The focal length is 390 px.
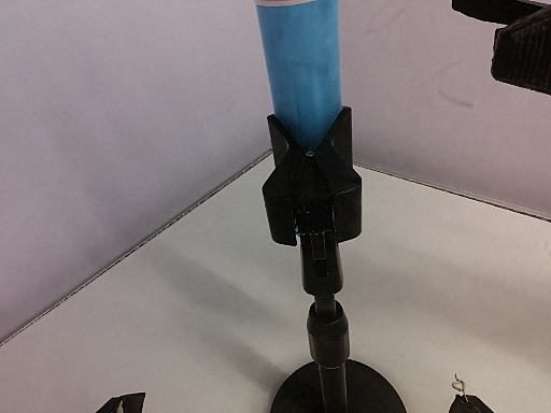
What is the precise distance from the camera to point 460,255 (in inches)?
17.21

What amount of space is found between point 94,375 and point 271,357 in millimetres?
175

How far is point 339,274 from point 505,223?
1.205 feet

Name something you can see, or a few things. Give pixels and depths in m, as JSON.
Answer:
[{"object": "black microphone stand", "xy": [350, 380], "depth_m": 0.324}]

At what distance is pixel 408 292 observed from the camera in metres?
0.408

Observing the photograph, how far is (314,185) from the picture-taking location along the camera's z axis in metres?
0.152

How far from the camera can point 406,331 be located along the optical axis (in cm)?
37.3

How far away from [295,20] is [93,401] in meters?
0.372

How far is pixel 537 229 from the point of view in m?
0.451

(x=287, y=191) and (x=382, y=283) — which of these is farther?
(x=382, y=283)

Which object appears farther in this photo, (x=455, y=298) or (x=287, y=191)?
(x=455, y=298)

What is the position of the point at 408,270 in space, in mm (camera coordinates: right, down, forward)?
(146, 70, 431)

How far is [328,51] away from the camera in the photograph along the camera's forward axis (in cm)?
16.3

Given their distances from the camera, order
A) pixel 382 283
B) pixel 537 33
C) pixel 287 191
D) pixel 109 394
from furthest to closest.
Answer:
1. pixel 382 283
2. pixel 109 394
3. pixel 287 191
4. pixel 537 33

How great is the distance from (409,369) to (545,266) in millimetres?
194

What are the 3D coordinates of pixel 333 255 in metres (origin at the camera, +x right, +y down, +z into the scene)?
(0.026, 0.023, 0.181)

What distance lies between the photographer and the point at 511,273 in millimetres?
408

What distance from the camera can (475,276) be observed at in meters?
0.411
